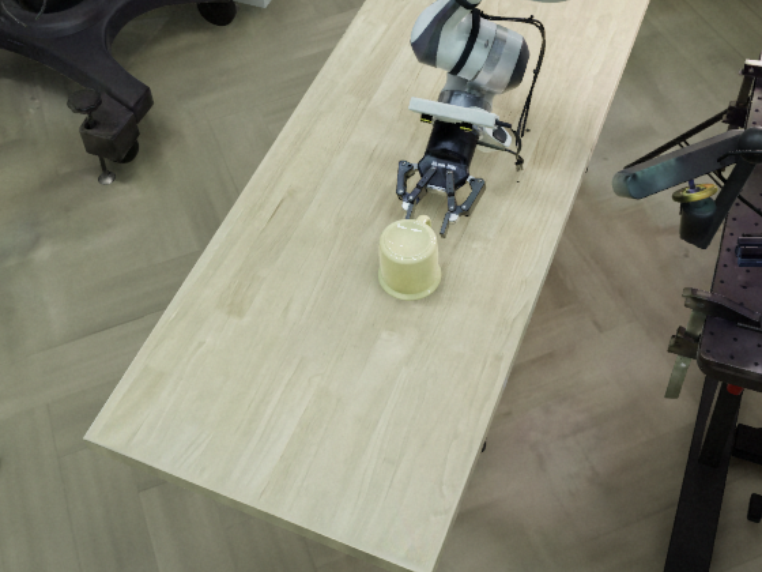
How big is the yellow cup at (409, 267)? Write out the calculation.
True span ≈ 12.1 cm
Endpoints: (409, 219), (409, 300)
Span in pixels = 300 − 219 = 81 px
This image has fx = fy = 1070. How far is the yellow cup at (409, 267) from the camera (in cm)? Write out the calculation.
Distance from the camera = focal length × true span / span in pixels = 1070 × 12.1 / 81 = 159.8 cm
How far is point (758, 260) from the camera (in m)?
1.485
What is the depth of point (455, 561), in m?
2.011
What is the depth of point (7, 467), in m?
2.233
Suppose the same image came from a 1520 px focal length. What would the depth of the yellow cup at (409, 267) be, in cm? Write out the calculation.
Distance from the camera = focal length × true span / span in pixels = 1520 × 12.1 / 81 = 227.1 cm
